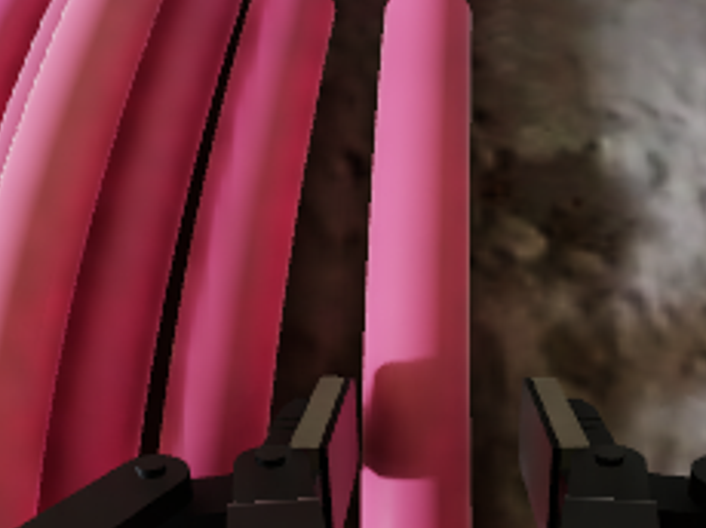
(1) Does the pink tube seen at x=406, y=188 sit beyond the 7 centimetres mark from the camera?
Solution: Yep.
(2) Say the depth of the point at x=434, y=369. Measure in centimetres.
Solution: About 15.5 centimetres.
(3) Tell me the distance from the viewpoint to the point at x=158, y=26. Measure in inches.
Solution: Around 7.3 inches.
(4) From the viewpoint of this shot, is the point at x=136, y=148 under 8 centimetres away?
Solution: Nope.
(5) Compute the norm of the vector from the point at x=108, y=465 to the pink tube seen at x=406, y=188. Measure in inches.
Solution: About 3.7 inches.
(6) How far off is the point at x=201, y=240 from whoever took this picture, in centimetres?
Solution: Looks like 16.8 centimetres.
